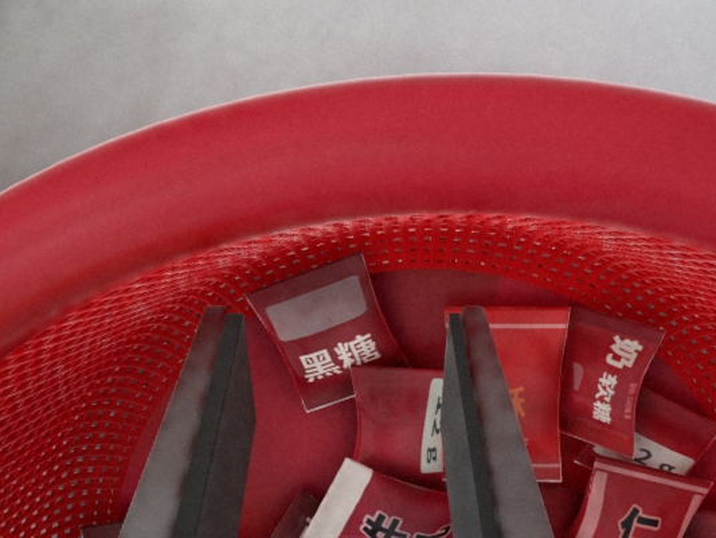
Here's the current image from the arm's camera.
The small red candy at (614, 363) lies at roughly 23.3 centimeters from the camera.
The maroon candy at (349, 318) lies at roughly 23.4 centimeters from the camera.
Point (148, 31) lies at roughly 23.9 centimeters from the camera.
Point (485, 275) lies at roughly 24.4 centimeters from the camera.
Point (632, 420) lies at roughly 23.7 centimeters from the camera.
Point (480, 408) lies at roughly 11.4 centimeters from the camera.
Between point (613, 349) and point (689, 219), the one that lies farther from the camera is point (613, 349).
